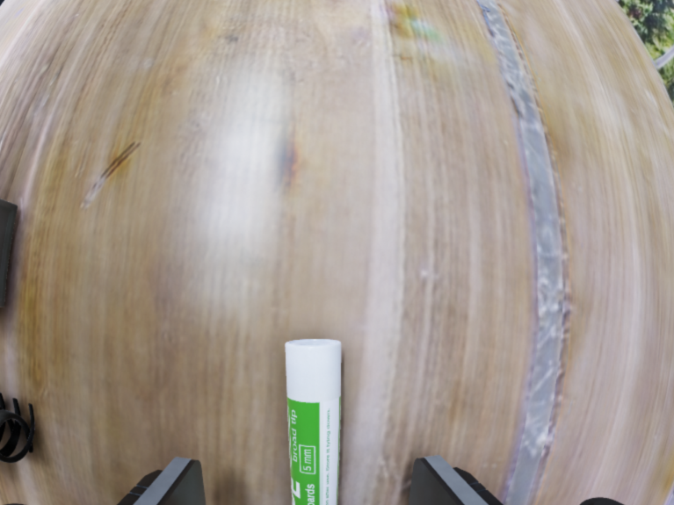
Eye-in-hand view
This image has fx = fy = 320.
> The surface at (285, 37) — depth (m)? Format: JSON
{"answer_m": 0.131}
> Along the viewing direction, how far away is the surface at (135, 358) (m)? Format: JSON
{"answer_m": 0.101}
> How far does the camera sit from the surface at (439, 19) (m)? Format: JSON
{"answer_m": 0.145}
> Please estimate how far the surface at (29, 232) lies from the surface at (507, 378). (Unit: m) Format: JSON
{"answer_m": 0.230}
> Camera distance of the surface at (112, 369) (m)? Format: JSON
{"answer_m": 0.099}
